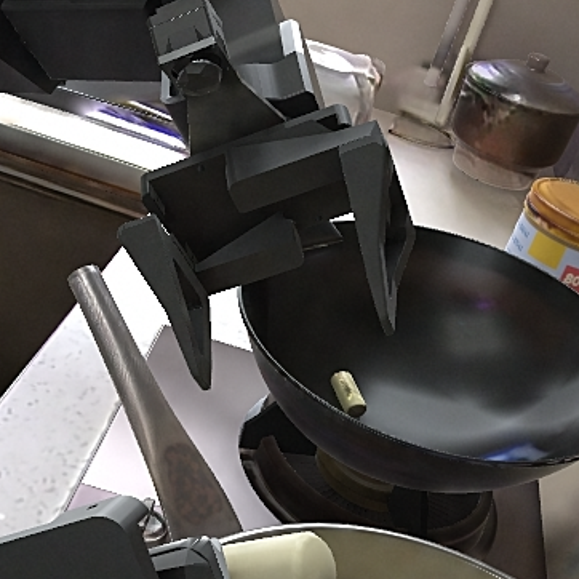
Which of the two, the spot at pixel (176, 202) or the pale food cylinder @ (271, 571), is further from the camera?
spot at pixel (176, 202)
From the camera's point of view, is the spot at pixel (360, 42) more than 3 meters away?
No
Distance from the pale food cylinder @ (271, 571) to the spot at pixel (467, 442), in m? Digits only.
0.581
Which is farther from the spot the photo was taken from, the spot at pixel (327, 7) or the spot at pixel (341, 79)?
spot at pixel (327, 7)
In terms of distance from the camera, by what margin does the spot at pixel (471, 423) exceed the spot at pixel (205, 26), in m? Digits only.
0.455
